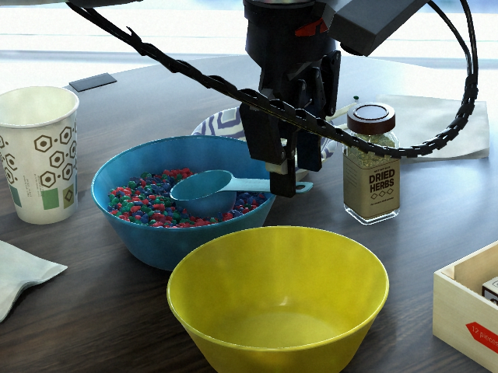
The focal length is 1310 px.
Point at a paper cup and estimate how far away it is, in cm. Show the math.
Position in the image: (35, 109)
Edges: (39, 85), (39, 224)
Size in pixels = 224 - 85 = 139 px
Real size: about 13.6 cm
Depth = focal length * real size / size in pixels = 1310 * 13.6 / 139 = 128.2 cm
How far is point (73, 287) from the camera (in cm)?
116.6
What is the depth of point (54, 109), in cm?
127.8
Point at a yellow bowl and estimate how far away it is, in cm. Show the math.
Position in the image: (318, 320)
Edges: (167, 299), (386, 299)
Size in pixels = 386 - 167 = 219 px
Real size: about 17.3 cm
Depth = focal length * real size / size in pixels = 1310 * 17.3 / 219 = 103.5 cm
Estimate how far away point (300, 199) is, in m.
1.282
